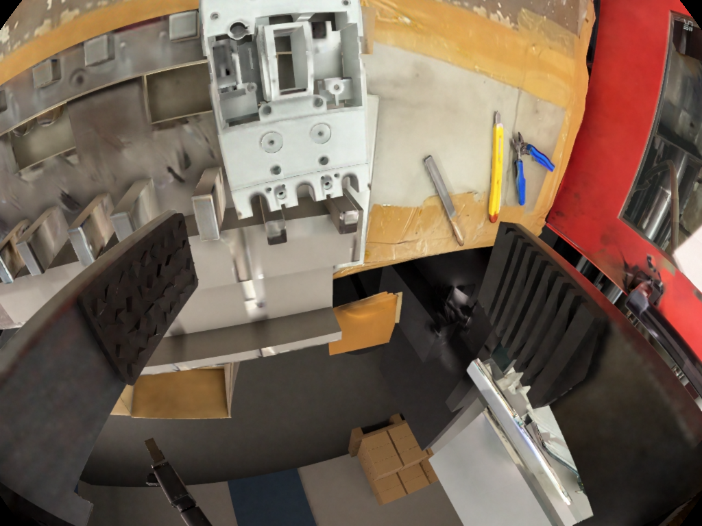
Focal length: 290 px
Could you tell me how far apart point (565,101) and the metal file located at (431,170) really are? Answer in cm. 24.7
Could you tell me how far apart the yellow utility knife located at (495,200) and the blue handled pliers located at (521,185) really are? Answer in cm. 4.9
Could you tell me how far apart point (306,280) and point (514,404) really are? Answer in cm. 74.9
